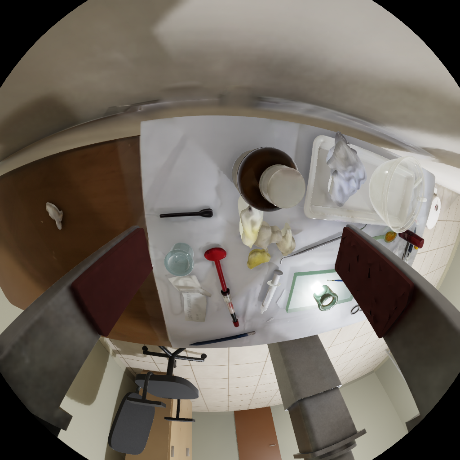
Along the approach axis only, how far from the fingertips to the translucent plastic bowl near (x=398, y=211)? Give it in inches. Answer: 6.1in
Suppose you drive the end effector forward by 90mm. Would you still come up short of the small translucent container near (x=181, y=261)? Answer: yes
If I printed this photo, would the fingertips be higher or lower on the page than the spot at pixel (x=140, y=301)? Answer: higher
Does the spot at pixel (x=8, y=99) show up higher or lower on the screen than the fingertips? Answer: higher
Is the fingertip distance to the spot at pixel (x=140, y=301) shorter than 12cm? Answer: no
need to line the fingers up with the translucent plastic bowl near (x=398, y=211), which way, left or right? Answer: right
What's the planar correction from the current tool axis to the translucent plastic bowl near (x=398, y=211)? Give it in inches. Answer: right: 10.0in; down: 0.6in
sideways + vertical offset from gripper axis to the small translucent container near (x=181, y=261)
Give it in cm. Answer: left: 7.5cm; down: 8.7cm
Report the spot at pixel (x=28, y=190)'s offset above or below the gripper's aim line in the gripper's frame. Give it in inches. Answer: up: 1.3in
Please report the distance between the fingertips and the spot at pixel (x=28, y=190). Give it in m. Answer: 0.373m
